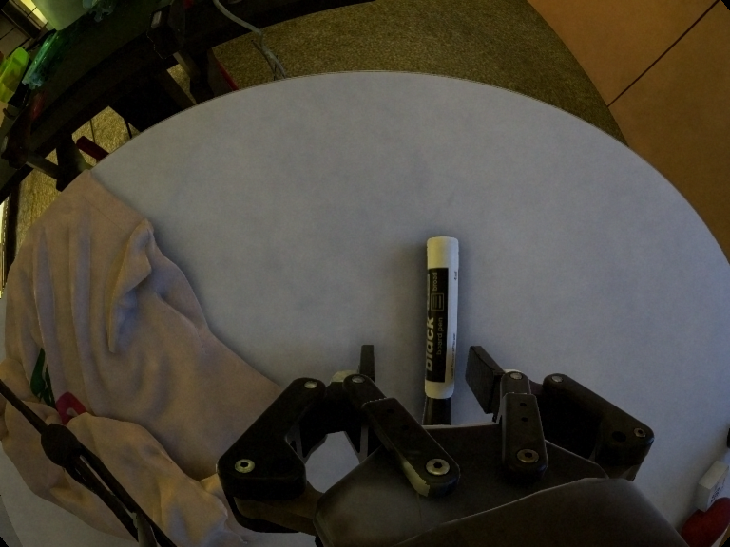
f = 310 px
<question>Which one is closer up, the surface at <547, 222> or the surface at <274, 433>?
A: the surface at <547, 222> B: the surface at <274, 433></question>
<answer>B: the surface at <274, 433></answer>
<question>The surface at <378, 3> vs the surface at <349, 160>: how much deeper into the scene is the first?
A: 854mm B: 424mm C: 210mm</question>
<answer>A: 854mm</answer>
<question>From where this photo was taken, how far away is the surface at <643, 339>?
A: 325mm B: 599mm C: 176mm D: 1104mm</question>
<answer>C: 176mm</answer>
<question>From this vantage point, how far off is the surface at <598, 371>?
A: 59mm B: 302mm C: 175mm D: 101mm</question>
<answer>C: 175mm</answer>
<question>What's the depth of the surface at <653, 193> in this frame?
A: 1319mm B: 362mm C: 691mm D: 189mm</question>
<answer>D: 189mm</answer>
